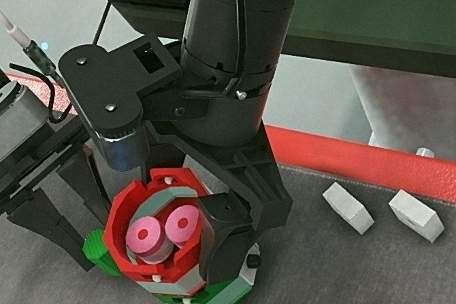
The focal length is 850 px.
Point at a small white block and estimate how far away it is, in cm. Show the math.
Pixel: (416, 221)
Edge pixels: (392, 198), (441, 232)
Size in pixels = sqrt((441 - 392)^2 + (232 - 198)^2) = 60 px
True size ≈ 3.9 cm
Depth = focal length * true size / size in pixels = 850 * 3.9 / 60 = 55.2 cm
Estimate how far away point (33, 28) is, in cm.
223.9
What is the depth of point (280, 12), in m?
0.456
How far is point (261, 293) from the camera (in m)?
0.613
